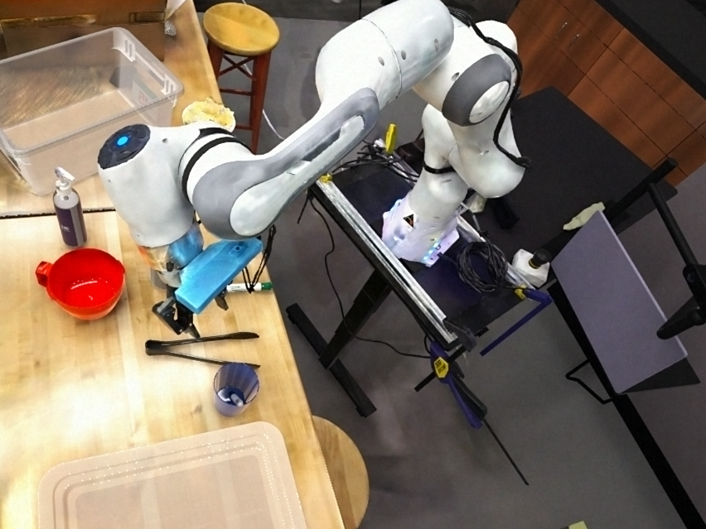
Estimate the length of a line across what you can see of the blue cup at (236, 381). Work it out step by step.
Actual size ~ 10.5 cm
Opposite edges: (236, 362), (236, 416)
Size in the image = 416 - 362 = 54 px
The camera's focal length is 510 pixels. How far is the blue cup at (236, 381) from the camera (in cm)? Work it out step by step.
Distance = focal length * actual size / size in the image = 510 * 10.5 / 54 = 99.2 cm
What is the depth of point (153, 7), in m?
1.305
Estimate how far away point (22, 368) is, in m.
0.943
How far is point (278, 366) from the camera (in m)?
1.051
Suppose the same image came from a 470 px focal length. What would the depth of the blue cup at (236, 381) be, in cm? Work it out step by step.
Distance = focal length * actual size / size in the image = 470 * 10.5 / 54 = 91.4 cm
